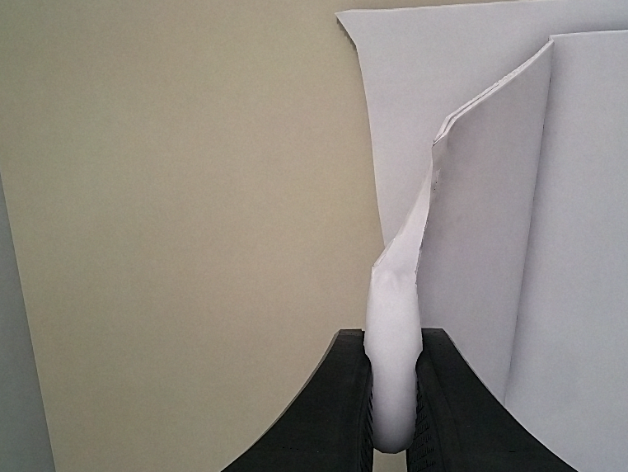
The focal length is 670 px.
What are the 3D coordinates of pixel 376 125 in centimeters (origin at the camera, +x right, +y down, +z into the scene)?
(1.8, -3.2, 18.9)

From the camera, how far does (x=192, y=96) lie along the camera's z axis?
0.21 m

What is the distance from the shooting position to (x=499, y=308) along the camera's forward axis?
0.552 ft

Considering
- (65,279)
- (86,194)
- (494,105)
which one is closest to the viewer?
(494,105)

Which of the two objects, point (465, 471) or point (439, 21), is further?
point (439, 21)

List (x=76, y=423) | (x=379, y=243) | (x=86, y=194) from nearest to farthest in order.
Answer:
(x=379, y=243) < (x=86, y=194) < (x=76, y=423)

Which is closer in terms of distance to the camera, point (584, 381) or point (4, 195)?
point (584, 381)

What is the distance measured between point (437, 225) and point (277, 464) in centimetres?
6.2

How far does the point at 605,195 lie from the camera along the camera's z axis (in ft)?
0.54

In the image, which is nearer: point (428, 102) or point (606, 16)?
point (606, 16)

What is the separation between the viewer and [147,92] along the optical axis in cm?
21.8

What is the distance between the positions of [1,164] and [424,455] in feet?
0.70

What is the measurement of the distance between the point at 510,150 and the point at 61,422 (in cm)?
24.4

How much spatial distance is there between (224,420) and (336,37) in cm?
15.5

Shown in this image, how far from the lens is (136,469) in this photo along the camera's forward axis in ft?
0.98

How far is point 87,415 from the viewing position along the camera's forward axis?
296 millimetres

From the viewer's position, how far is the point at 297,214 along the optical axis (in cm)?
21.4

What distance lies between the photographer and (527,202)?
0.549 feet

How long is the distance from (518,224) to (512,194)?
0.046ft

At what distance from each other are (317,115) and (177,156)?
0.176 ft

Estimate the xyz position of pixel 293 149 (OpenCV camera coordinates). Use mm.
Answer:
(-6, -26, 205)

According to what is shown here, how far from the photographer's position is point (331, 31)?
0.18 m

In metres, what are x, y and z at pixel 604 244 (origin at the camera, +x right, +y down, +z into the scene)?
(0.076, 0.002, 0.171)
